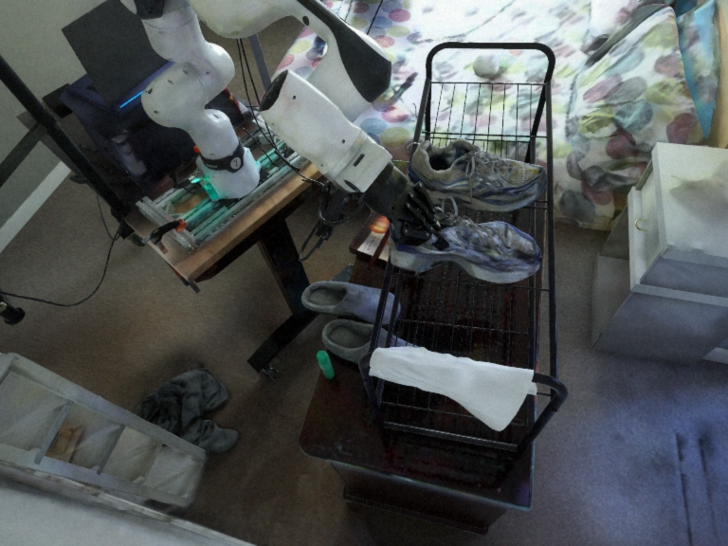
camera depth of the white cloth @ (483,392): 61.3 centimeters
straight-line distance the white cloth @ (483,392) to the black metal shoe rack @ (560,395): 10.7 centimeters
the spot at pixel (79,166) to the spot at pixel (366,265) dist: 83.6 centimeters
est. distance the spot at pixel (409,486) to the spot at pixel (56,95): 189.0 centimeters
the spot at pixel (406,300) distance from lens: 115.9 centimeters
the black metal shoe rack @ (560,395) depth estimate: 62.1 centimeters
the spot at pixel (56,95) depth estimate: 175.4 centimeters
